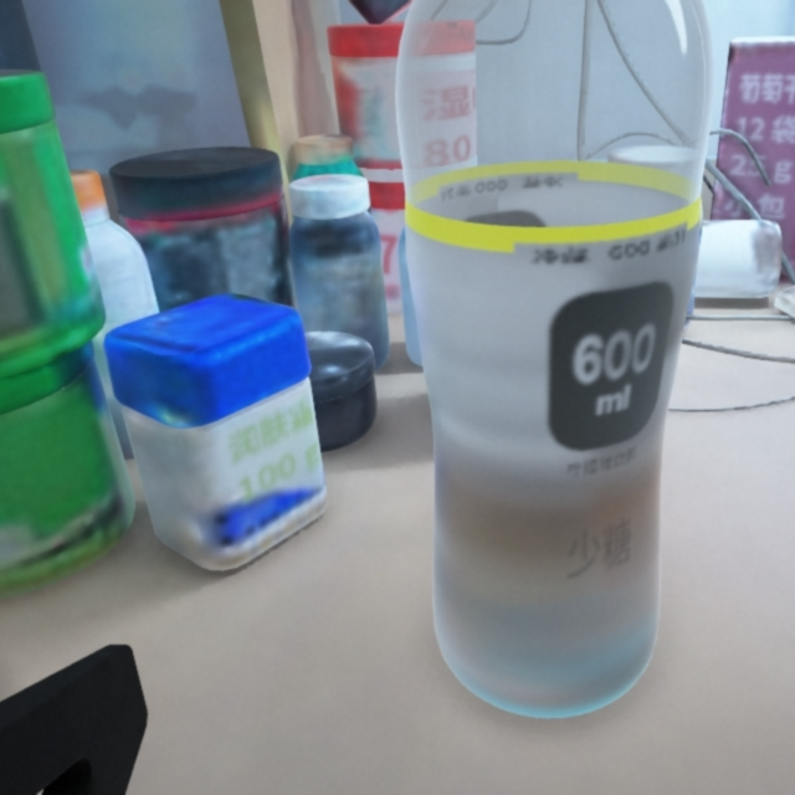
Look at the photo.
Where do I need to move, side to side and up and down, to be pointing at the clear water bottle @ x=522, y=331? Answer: Right: 0.7 cm, then up: 2.7 cm.
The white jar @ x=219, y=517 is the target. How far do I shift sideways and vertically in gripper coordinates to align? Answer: Left: 9.8 cm, then down: 7.1 cm.
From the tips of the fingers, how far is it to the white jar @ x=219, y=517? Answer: 19.8 cm.
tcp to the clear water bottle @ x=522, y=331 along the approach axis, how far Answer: 7.6 cm.
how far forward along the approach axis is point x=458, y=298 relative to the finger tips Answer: 8.1 cm.
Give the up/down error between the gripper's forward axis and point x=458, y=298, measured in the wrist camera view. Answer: Up: 3.2 cm.
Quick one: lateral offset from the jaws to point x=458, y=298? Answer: Left: 0.7 cm.
